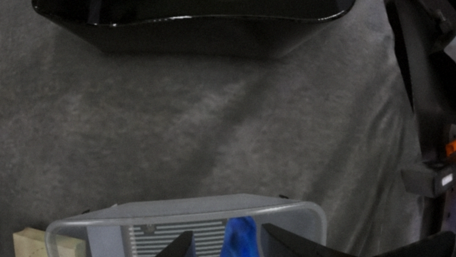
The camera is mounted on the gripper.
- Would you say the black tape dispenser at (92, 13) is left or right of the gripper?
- left
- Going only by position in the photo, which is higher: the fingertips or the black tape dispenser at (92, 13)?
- the black tape dispenser at (92, 13)
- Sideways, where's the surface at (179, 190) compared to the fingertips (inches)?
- left: 1.0 inches
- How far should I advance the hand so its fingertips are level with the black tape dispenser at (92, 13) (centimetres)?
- 1.7 centimetres
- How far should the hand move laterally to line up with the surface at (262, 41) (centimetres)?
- right: 2.1 centimetres
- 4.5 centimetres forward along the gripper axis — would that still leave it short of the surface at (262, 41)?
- nope
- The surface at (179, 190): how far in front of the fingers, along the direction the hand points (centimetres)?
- 4.6 centimetres
